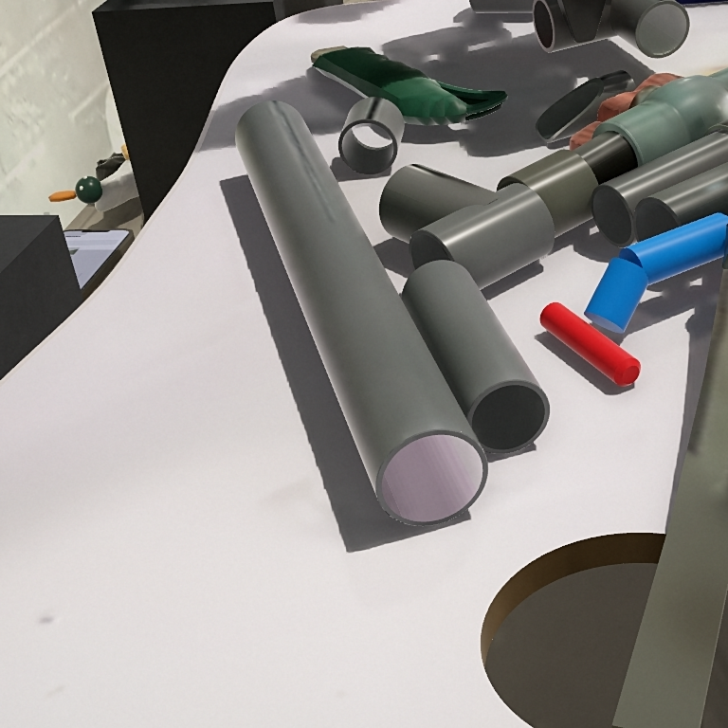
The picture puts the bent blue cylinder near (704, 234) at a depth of 49.4 centimetres.
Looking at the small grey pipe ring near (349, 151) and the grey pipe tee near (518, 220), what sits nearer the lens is the grey pipe tee.
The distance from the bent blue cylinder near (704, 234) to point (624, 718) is 20.5 centimetres.
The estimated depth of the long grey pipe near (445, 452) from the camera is 44.2 centimetres.
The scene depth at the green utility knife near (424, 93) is 67.6 centimetres.
